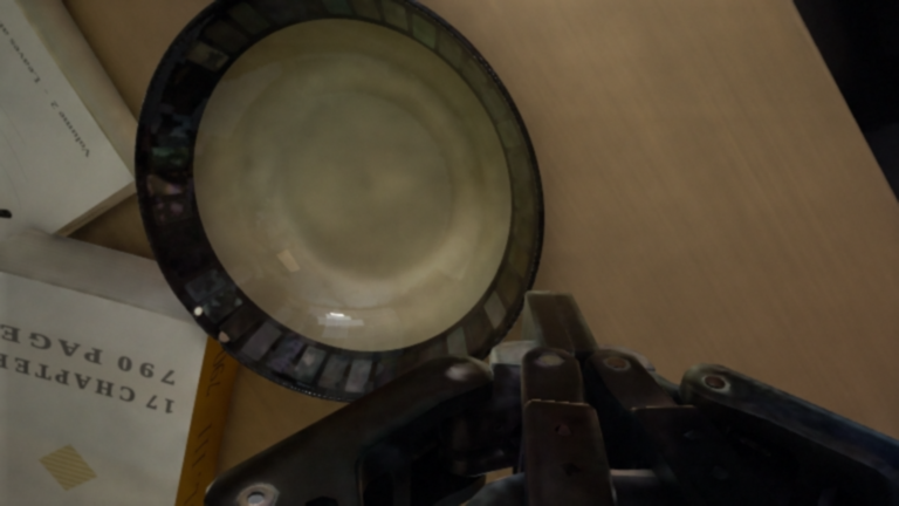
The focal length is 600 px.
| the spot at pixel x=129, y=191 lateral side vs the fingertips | left |
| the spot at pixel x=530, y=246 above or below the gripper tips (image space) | above |
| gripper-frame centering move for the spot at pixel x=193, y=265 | left 0.162 meters and down 0.035 meters |
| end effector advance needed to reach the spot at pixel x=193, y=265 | 0.140 meters |
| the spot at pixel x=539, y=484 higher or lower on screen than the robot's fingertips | lower |
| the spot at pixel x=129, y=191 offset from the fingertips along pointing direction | 0.193 meters |
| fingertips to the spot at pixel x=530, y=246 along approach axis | 0.093 meters |
